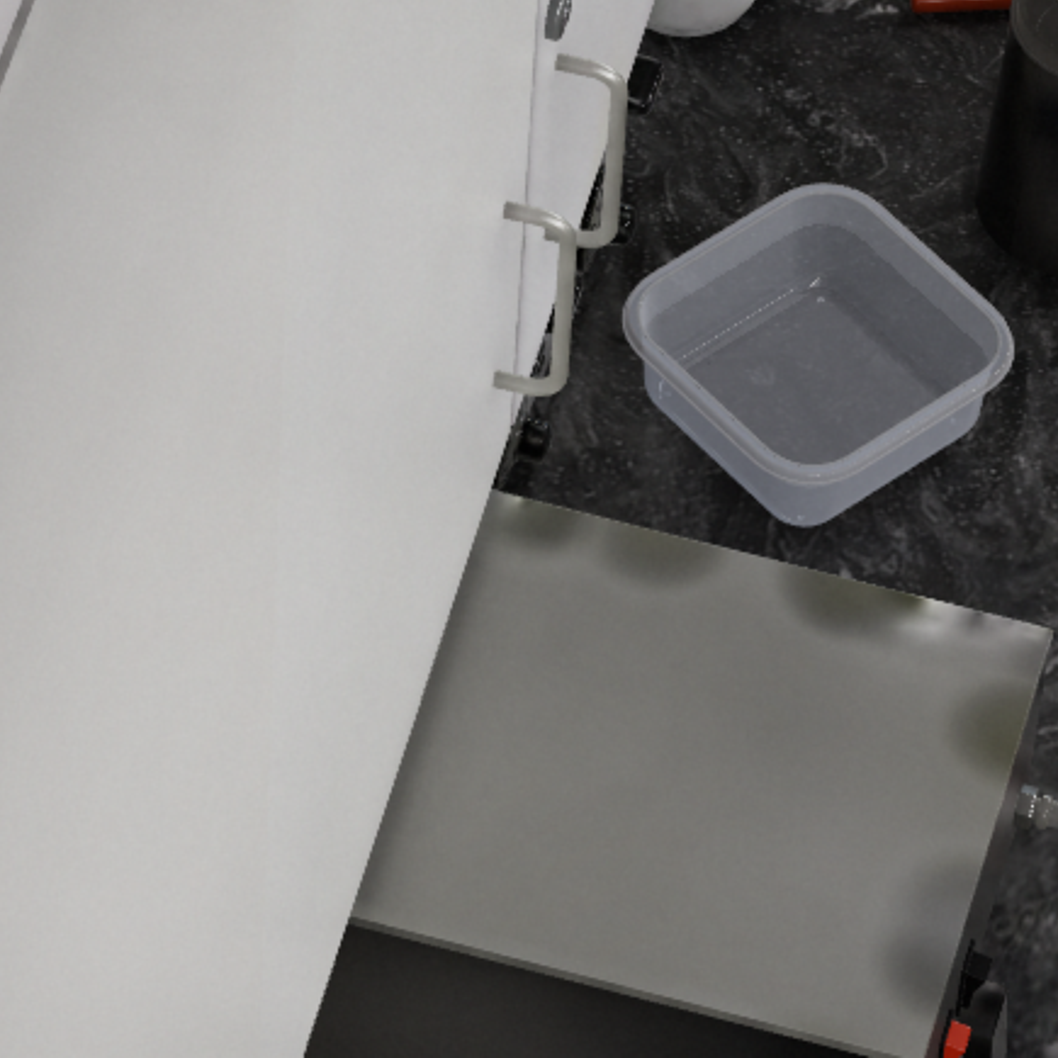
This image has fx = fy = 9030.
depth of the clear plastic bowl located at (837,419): 4.3 m.
